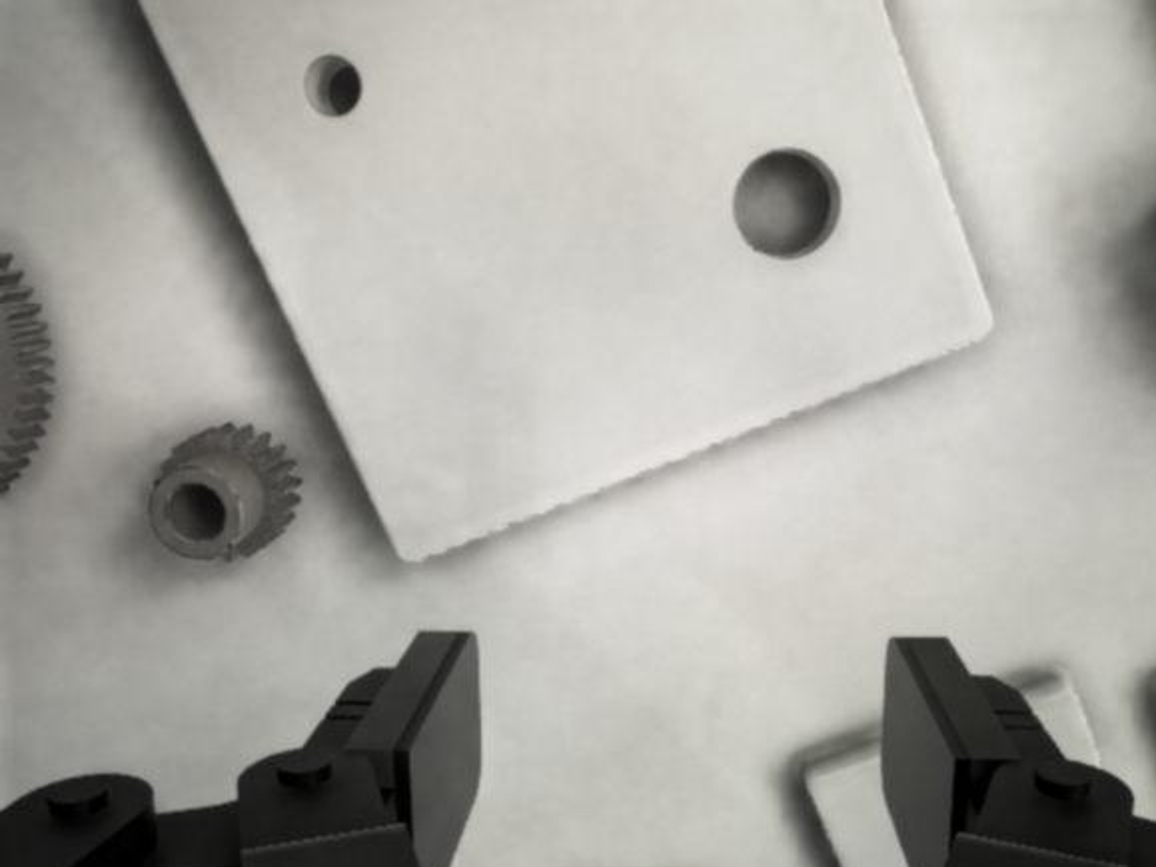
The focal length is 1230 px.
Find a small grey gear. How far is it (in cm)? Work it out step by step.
Position in the image: (210, 474)
Edges: (157, 536), (280, 459)
Size in pixels = sqrt((280 - 157)^2 + (536 - 459)^2) = 145 px
Actual size: about 2.5 cm
Depth = focal length * actual size / size in pixels = 1230 * 2.5 / 145 = 21.2 cm
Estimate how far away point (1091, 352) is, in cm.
20.8
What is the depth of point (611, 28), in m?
0.187
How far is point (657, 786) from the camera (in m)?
0.229
